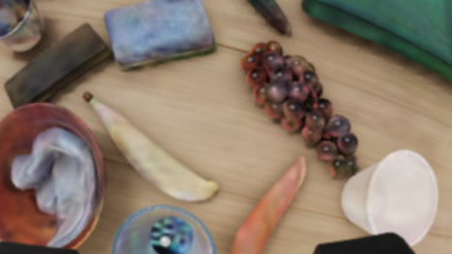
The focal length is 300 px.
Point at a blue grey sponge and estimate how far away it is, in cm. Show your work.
Pixel: (143, 43)
Endpoints: (110, 42), (209, 21)
Apparent size = sqrt((209 - 110)^2 + (42 - 21)^2) = 101 px
Actual size: about 11.2 cm
Depth = focal length * actual size / apparent size = 300 * 11.2 / 101 = 33.3 cm
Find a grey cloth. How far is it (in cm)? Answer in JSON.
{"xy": [77, 182], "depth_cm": 27.2}
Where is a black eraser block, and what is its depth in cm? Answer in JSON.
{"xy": [87, 48], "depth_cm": 29.9}
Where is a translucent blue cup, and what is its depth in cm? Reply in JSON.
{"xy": [171, 250], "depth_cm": 28.6}
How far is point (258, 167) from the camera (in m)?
0.306
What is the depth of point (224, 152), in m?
0.308
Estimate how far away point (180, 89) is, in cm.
31.8
